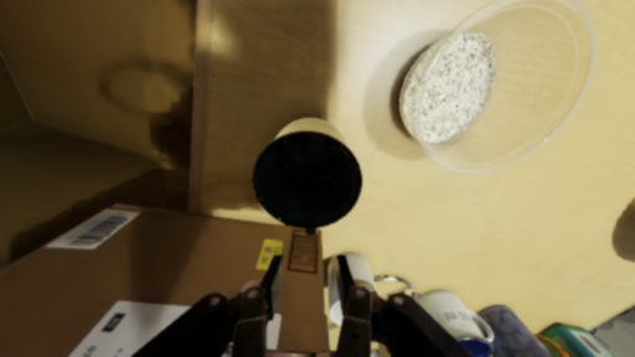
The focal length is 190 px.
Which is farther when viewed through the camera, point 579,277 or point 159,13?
point 159,13

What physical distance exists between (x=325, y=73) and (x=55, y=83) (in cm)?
75.9

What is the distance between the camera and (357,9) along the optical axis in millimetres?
196

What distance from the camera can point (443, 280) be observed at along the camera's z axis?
37.7 cm

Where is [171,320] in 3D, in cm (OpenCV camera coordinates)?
(-13.1, 12.8, 17.6)

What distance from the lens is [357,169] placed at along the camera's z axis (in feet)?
0.566

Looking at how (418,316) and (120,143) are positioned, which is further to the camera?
(120,143)

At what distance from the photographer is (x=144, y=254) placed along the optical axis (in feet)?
0.750

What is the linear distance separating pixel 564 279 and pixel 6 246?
42.73 inches

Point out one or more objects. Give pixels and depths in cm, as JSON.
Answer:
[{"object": "dark mug", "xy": [318, 193], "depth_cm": 25.1}, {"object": "clear bowl", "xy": [551, 46], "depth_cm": 16.3}]

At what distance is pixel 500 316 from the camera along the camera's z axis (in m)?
0.388

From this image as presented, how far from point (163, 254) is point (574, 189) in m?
0.568

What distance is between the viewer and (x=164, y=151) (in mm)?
601

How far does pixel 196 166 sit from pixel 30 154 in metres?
0.615

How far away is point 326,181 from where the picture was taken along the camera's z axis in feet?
0.888

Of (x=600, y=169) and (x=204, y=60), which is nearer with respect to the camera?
(x=204, y=60)

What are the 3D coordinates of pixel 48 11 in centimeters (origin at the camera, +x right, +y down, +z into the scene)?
(-59.0, -36.7, 42.8)

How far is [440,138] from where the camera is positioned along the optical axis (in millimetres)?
244
